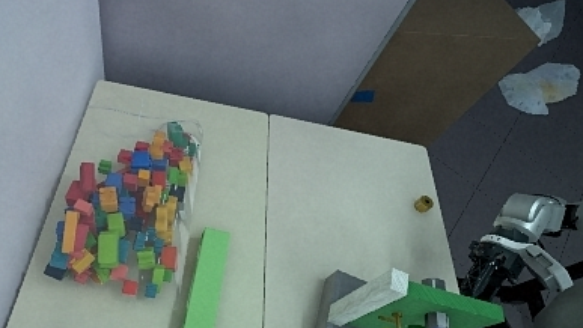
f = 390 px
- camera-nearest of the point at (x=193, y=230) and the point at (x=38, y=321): the point at (x=38, y=321)
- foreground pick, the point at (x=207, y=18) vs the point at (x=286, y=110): the point at (x=207, y=18)
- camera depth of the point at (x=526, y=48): 1.104 m
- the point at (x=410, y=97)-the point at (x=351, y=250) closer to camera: the point at (x=351, y=250)
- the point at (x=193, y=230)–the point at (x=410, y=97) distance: 0.736 m
